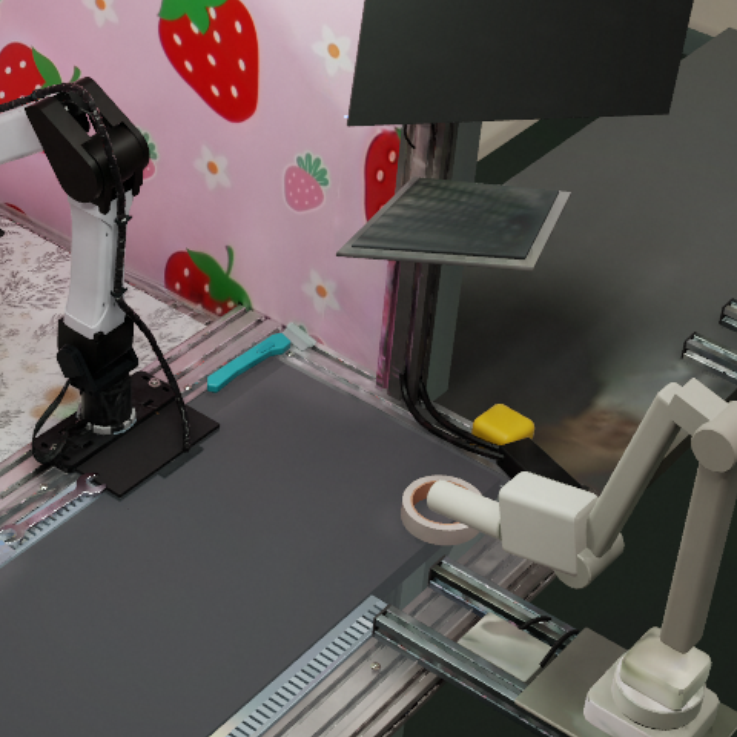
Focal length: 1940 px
(1) Distance between the yellow block located at 498,432 and the spot at 501,298 please
Round it.
Solution: 1 foot
(2) Is the spot at 278,243 at less than 20 feet from the camera? Write 1 for yes and 0 for no.
Solution: 1
(3) The spot at 516,114 or the spot at 82,54, farther from camera?
Solution: The spot at 82,54
(4) depth from camera for the yellow block located at 498,432
Round it.
Solution: 8 feet
(5) Quick one: depth of the spot at 570,106? Round it.
Solution: 7 feet
(6) I want to know how far the spot at 641,269 is from the camera. Round it.
Solution: 9 feet
(7) Give an estimate of the distance between the spot at 492,192 and the spot at 641,269. Round it.
Solution: 2 feet
(8) Please tell me the depth of the spot at 492,192 as seen from the camera. Round it.
Solution: 7 feet
